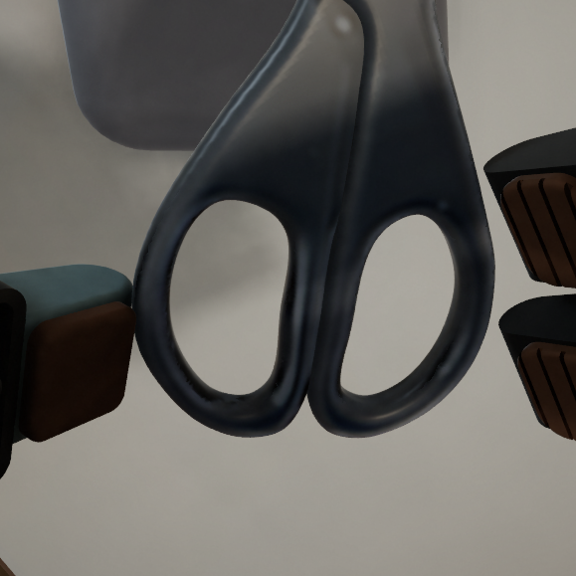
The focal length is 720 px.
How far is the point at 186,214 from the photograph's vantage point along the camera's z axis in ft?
0.35

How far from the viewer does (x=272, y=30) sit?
10.92 inches

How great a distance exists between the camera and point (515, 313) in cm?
12.0

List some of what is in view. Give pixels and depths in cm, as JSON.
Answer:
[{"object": "scissors", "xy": [343, 174], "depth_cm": 10.8}]

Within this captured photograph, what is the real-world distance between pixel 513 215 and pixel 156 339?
0.06m

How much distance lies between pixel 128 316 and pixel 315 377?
34 millimetres

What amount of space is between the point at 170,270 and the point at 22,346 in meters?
0.03

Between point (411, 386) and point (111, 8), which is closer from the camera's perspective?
point (411, 386)

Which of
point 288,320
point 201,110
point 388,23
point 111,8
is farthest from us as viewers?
point 201,110

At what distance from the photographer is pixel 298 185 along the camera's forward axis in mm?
108

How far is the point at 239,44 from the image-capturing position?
279mm

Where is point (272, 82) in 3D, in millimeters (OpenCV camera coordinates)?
(-2, -29, 100)

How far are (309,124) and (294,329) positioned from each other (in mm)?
34

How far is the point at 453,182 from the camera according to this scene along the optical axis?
110 mm

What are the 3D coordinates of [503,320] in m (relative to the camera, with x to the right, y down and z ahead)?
(0.036, 0.005, 0.120)

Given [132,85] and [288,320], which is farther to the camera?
[132,85]

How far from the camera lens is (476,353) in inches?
4.97

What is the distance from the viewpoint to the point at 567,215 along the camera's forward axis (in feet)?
0.31
